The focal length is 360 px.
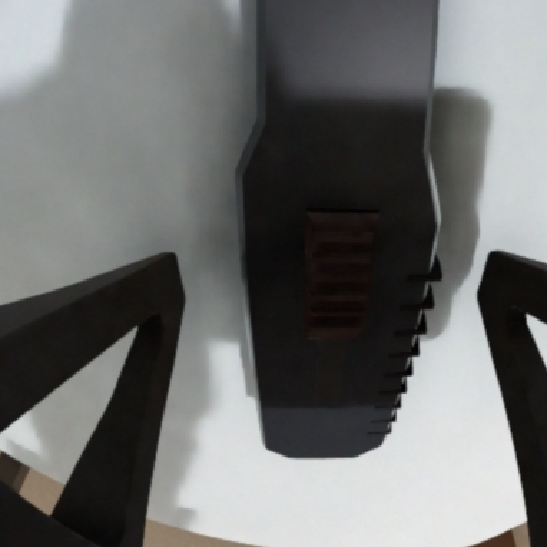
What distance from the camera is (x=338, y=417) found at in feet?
0.296

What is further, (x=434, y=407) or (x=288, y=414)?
(x=434, y=407)

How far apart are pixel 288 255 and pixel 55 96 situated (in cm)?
6.6

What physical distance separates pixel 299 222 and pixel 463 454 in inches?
6.36

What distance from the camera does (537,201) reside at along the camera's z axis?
0.239 ft

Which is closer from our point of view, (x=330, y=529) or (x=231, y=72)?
(x=231, y=72)

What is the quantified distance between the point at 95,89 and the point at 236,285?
2.32 inches

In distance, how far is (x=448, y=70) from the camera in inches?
2.30

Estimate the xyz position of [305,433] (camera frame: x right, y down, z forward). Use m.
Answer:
(0.008, 0.045, 0.096)

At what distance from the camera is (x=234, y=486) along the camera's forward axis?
0.577 ft

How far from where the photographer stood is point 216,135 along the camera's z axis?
7.1 cm

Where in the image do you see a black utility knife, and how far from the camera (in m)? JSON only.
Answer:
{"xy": [347, 106], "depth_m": 0.049}

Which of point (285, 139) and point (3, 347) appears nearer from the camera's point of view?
point (3, 347)

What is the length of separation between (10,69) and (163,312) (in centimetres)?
7.1

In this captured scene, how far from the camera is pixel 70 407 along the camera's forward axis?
0.477 feet

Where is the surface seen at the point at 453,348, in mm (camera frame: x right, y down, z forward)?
(56, 25, 103)

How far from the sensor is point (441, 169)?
0.071 metres

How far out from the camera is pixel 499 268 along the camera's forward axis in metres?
0.069
